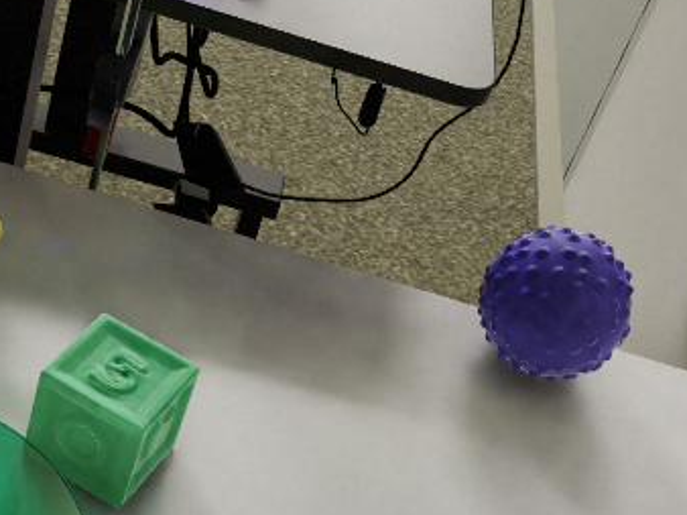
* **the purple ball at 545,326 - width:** 8.1 centimetres
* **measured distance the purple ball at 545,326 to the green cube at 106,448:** 25.7 centimetres
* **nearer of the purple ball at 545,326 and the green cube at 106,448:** the green cube
